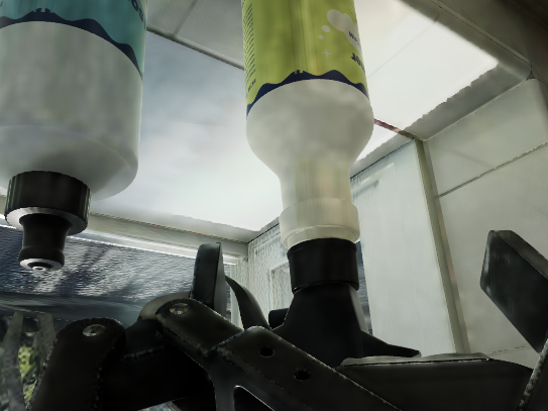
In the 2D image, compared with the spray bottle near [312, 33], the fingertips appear lower.
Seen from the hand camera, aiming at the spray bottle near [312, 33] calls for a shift up.
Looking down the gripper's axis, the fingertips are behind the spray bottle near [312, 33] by 10.8 cm.
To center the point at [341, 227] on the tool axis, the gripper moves 0.8 cm right and 1.3 cm down.
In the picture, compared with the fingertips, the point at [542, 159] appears higher.
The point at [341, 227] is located 5.4 cm from the end effector's fingertips.
